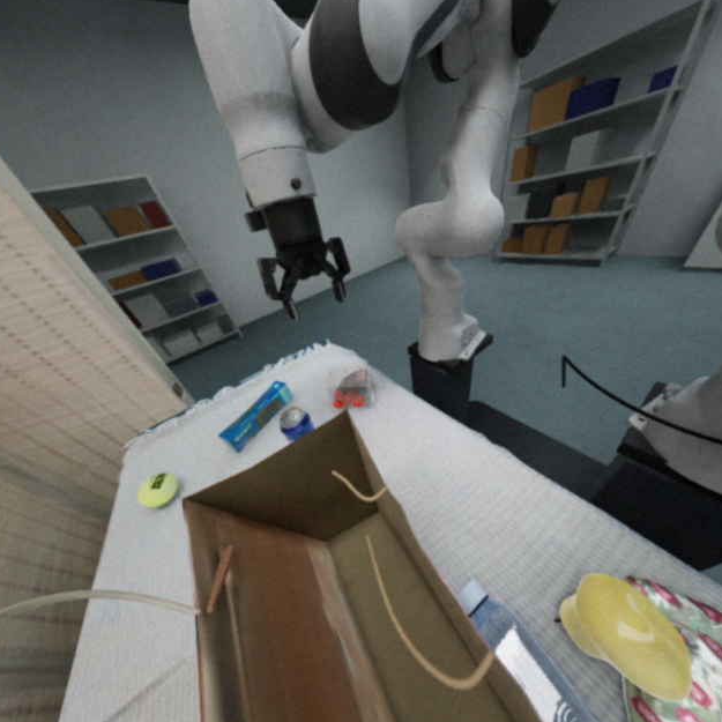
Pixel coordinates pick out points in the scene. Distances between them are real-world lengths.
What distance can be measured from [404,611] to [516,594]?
14.7cm

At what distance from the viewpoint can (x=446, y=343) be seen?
628 millimetres

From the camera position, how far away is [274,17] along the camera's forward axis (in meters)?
0.235

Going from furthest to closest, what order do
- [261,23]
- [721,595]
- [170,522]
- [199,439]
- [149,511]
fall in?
[199,439] > [149,511] > [170,522] > [721,595] > [261,23]

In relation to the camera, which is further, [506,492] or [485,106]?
[485,106]

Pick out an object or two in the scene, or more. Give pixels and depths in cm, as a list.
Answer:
- clear plastic box [343,392]: 57.1 cm
- blue box [240,433]: 56.1 cm
- brown paper bag [361,616]: 29.6 cm
- yellow pear [652,650]: 18.7 cm

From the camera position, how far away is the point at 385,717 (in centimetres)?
21.7

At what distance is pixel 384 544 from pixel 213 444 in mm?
516

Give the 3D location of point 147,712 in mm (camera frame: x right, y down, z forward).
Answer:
(-264, 436, 269)

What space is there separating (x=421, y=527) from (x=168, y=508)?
0.537 metres

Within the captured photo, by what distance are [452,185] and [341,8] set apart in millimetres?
335

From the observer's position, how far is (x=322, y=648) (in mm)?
198

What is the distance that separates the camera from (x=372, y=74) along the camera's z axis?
215mm

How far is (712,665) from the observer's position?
202 millimetres

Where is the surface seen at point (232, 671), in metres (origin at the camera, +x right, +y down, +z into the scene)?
(-0.070, 0.171, 0.120)

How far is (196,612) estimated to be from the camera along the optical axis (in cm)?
12.5

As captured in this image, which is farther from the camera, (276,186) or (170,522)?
(170,522)

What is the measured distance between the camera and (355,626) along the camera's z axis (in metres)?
0.281
